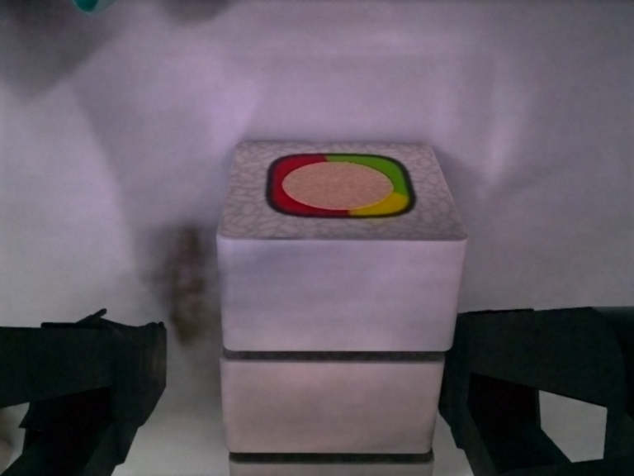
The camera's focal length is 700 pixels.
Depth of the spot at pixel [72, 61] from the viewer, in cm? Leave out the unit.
12.5
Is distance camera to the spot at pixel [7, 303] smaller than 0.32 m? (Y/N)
Y
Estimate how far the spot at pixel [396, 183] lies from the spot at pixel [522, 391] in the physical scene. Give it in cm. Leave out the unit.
4.2
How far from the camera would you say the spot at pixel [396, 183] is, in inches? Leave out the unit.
4.6
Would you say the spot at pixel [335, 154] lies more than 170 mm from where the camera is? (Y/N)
N
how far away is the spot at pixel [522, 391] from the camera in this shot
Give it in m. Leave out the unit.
0.120
